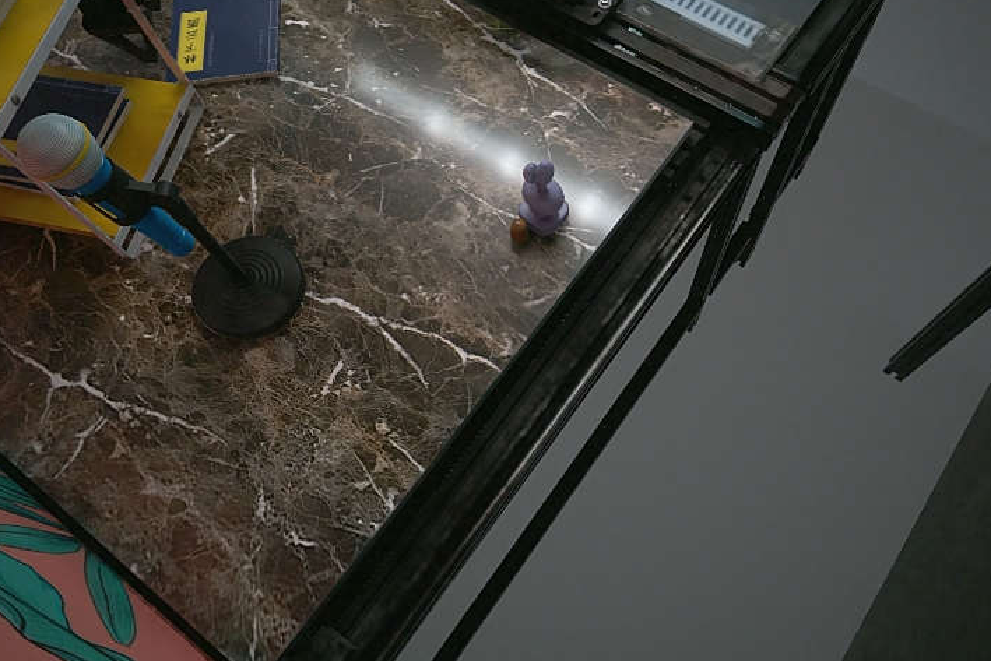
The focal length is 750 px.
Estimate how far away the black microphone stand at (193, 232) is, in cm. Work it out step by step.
True size ≈ 19.0 cm
Edges: (142, 181), (285, 323)
Size in the image = sqrt((285 - 142)^2 + (323 - 181)^2) = 202 px
Depth = focal length * true size / size in the image = 750 * 19.0 / 202 = 70.5 cm
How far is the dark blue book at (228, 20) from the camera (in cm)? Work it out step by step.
True size ≈ 13.3 cm
Edges: (172, 20), (280, 20)
Size in the image = 280 - 172 = 108 px
Depth = focal length * true size / size in the image = 750 * 13.3 / 108 = 92.4 cm
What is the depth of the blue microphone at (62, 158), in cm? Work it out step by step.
True size ≈ 5.0 cm
Edges: (54, 185), (76, 120)
Size in the image = sqrt((76 - 54)^2 + (185 - 120)^2) = 69 px
Depth = focal length * true size / size in the image = 750 * 5.0 / 69 = 54.3 cm
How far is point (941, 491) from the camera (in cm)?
70.8
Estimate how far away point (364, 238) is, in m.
0.788
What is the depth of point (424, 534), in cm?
72.9
